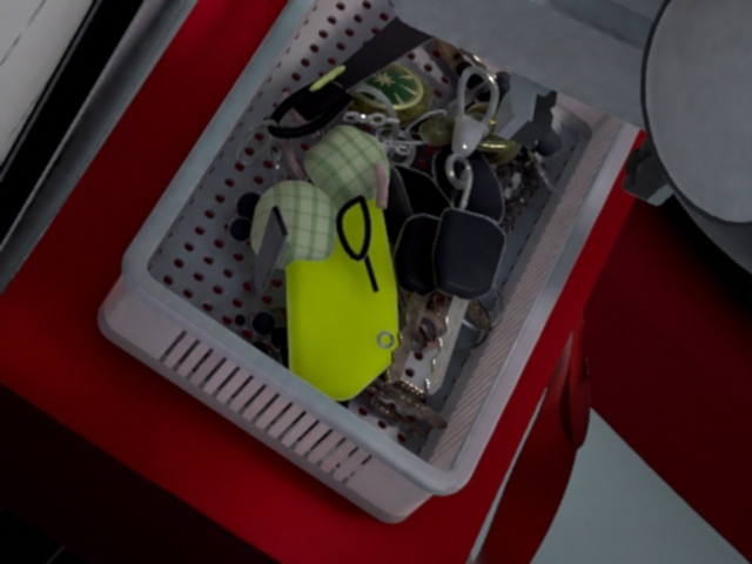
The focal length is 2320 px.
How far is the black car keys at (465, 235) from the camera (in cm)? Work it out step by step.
True size ≈ 3.9 cm
Endpoints: (410, 217), (504, 248)
Size in the image = √((504 − 410)² + (248 − 217)²) = 99 px
Depth = focal length × true size ÷ size in the image = 2320 × 3.9 ÷ 99 = 91.4 cm
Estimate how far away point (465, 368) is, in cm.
93.9
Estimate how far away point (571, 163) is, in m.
1.010
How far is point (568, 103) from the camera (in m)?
1.015
